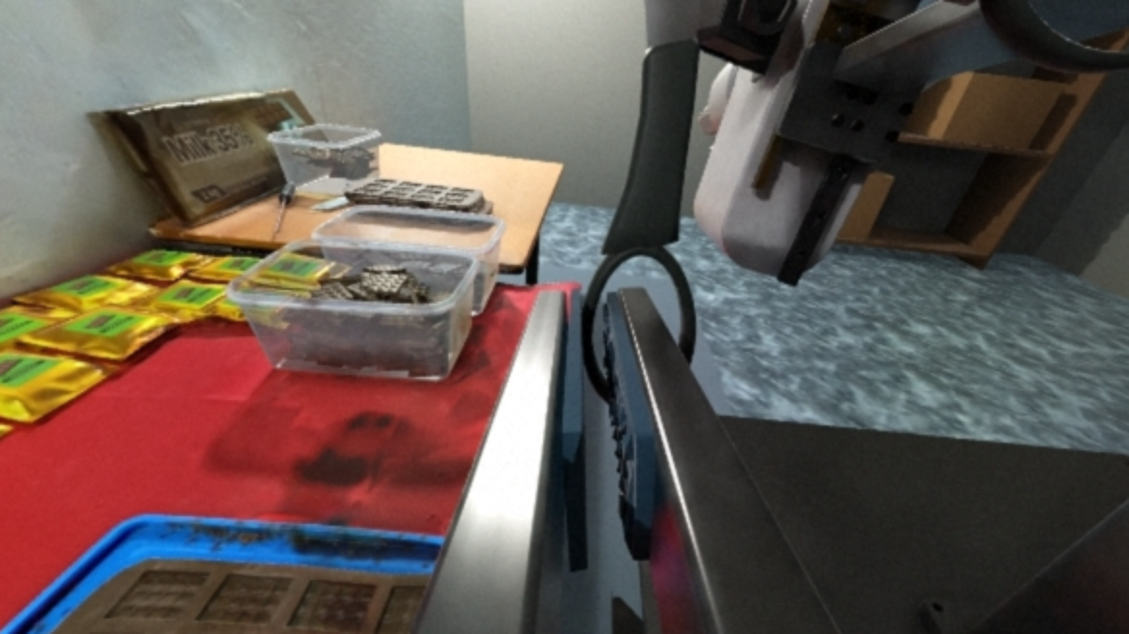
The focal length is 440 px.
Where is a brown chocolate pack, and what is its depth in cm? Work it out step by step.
Location: (178, 151)
Edges: (198, 98), (212, 214)
Size in the image = √((212 − 198)² + (214 − 98)²) = 117 px
True size ≈ 16.8 cm
Depth = focal length × true size / size in the image = 440 × 16.8 / 117 = 63.2 cm
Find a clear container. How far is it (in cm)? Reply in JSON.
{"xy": [437, 227], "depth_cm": 58.3}
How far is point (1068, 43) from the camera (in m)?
0.066
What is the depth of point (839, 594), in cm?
32.3
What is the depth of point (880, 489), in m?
0.412
